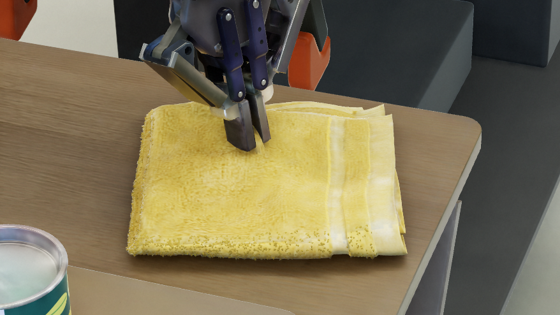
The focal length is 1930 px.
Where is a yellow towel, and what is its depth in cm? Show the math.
Location: (338, 187)
Edge pixels: (133, 181), (398, 181)
Size in pixels = 398 - 133 = 265 px
True size ≈ 18.4 cm
Depth = focal length * true size / size in pixels = 1930 * 18.4 / 265 = 134.0 cm
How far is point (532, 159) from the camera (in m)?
2.298
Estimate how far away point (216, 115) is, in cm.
129.0
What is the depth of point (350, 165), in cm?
130.0
